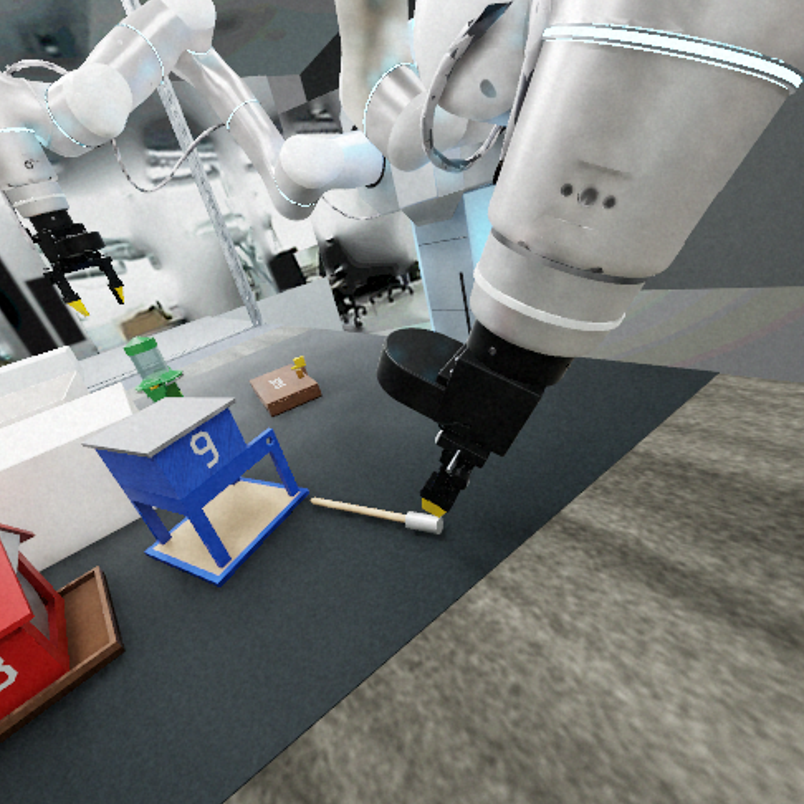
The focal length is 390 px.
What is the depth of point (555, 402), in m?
0.561
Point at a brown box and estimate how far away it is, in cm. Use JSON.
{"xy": [277, 394], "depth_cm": 81.3}
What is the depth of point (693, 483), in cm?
37.3
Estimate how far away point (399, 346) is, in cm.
29.5
